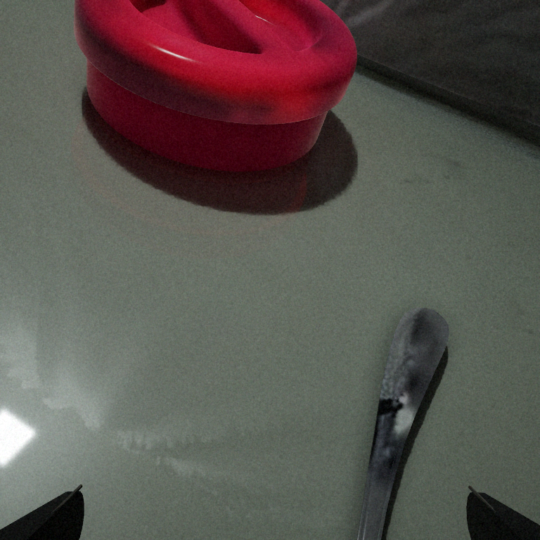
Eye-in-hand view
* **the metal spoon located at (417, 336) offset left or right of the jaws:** Right 5.7 centimetres.
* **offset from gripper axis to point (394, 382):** Right 4.4 centimetres / down 2.0 centimetres.
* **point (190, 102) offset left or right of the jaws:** Left 3.3 centimetres.
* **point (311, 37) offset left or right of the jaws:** Right 2.1 centimetres.
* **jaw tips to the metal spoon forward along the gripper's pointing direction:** 13.2 centimetres.
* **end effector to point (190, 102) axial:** 15.9 centimetres.
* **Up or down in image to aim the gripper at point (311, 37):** Up.
